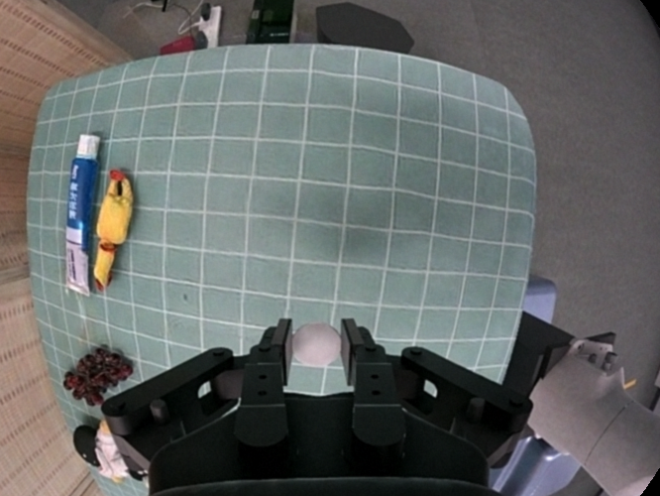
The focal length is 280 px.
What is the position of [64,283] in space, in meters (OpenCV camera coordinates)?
(-0.366, 0.050, 0.269)

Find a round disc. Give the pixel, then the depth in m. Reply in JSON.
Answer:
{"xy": [325, 342], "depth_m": 0.151}

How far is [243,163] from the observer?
0.27 metres

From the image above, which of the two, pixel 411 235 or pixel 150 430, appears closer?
pixel 150 430

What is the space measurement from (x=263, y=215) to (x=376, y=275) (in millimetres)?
128

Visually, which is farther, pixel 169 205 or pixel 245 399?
pixel 169 205

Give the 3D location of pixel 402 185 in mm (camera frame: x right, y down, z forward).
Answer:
(74, -63, 276)

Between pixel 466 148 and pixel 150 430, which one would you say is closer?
pixel 150 430

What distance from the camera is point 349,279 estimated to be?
0.28 meters

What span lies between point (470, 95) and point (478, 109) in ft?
0.06

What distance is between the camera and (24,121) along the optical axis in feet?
1.12

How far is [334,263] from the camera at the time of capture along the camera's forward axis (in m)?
0.28

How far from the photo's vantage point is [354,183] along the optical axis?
0.27m

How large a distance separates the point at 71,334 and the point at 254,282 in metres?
0.31

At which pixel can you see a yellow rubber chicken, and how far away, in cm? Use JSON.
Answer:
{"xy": [119, 204], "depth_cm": 23.9}

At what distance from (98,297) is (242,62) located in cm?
33.6

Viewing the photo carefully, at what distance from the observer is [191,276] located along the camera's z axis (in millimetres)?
277

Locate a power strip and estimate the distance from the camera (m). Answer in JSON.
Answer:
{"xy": [211, 33], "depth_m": 0.882}

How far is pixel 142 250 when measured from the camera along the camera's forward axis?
0.27m

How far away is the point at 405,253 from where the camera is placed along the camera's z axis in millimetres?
284
